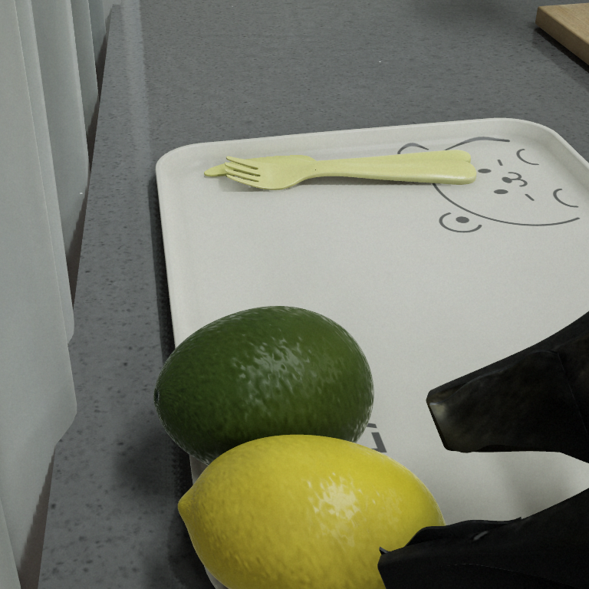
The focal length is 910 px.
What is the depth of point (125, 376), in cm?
42.0
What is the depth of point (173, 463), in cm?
37.1
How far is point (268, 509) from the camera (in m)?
0.277
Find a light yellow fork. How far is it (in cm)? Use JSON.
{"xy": [433, 172], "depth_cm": 55.6}
